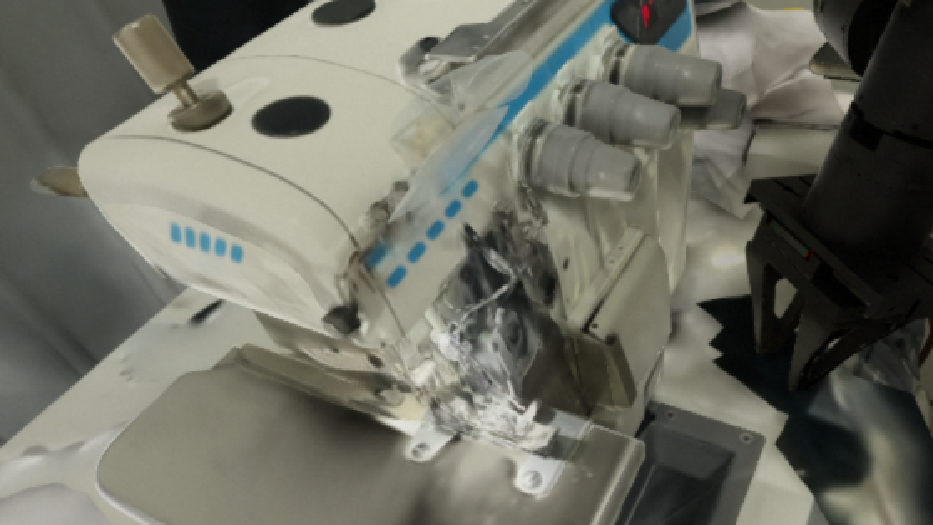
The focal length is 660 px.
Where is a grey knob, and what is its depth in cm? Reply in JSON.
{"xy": [632, 127], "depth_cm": 24.7}
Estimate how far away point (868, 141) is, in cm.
28.6
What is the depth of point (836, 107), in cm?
58.6
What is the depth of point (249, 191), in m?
0.183
